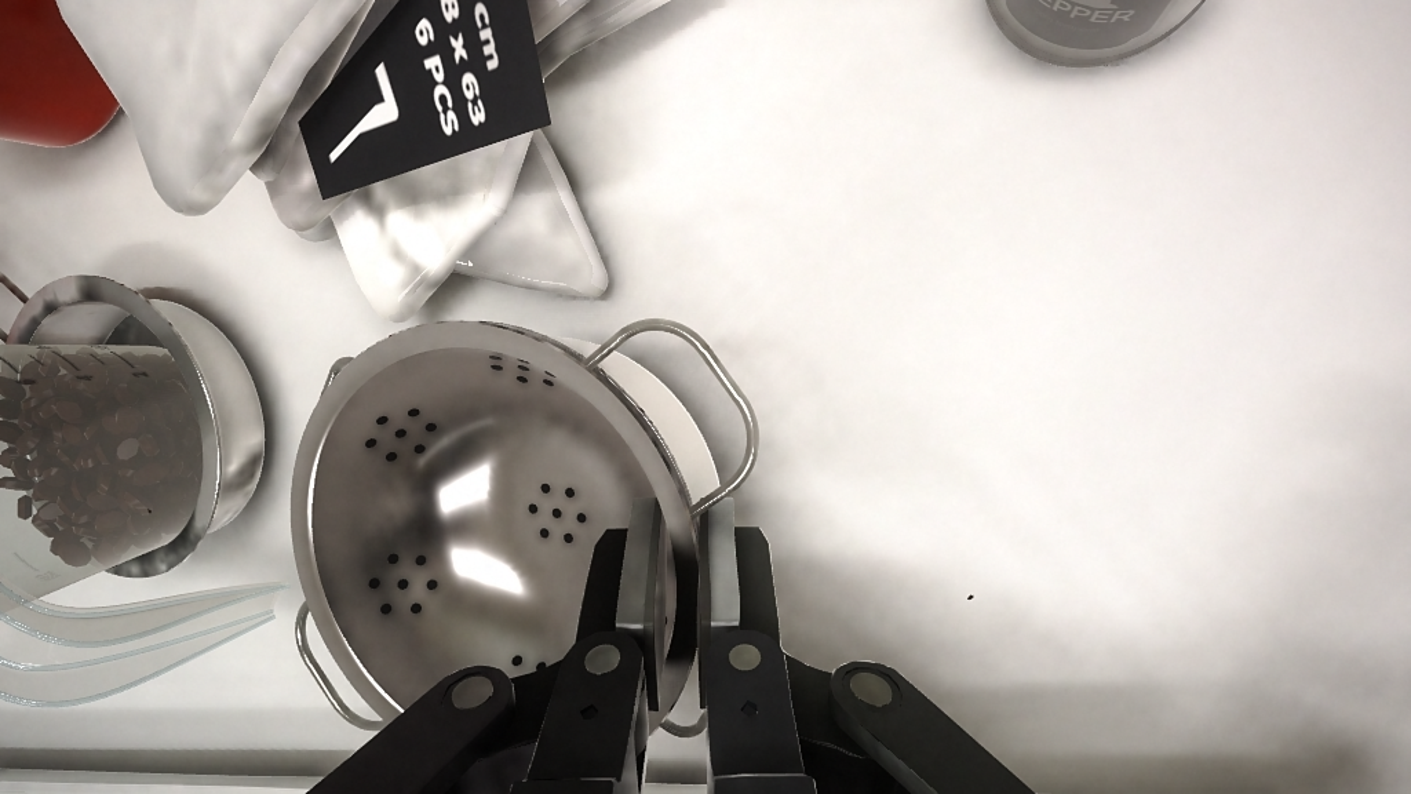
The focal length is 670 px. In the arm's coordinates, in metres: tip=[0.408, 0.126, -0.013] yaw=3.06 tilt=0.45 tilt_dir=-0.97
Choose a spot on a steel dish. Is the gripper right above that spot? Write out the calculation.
Steel dish: pixel (212, 390)
Where the gripper would land: (712, 500)
Error right in the picture ≈ -0.167 m
Error up in the picture ≈ 0.020 m
Picture right, in the arm's axes = (cos(yaw), sin(yaw)) = (cos(3.06), sin(3.06)) = (-0.997, 0.082)
Picture up, in the arm's axes = (-sin(yaw), cos(yaw)) = (-0.082, -0.997)
Move = error right * picture right + error up * picture up = -0.167 * (-0.997, 0.082) + 0.020 * (-0.082, -0.997) = (0.165, -0.034) m
Target = tip + move = (0.408, 0.126) + (0.165, -0.034) = (0.573, 0.092) m
Length of the move = sqrt(0.165^2 + (-0.034)^2) = 0.168 m
Lined up (within 0.02 m)? 0.168 >= 0.02, so no
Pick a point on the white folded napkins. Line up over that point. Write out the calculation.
White folded napkins: pixel (451, 189)
Where the gripper would land: (712, 500)
Error right in the picture ≈ -0.069 m
Error up in the picture ≈ 0.078 m
Picture right, in the arm's axes = (cos(yaw), sin(yaw)) = (cos(3.06), sin(3.06)) = (-0.997, 0.082)
Picture up, in the arm's axes = (-sin(yaw), cos(yaw)) = (-0.082, -0.997)
Move = error right * picture right + error up * picture up = -0.069 * (-0.997, 0.082) + 0.078 * (-0.082, -0.997) = (0.062, -0.083) m
Target = tip + move = (0.408, 0.126) + (0.062, -0.083) = (0.470, 0.043) m
Length of the move = sqrt(0.062^2 + (-0.083)^2) = 0.104 m
Lined up already (within 0.02 m)? 0.104 >= 0.02, so no
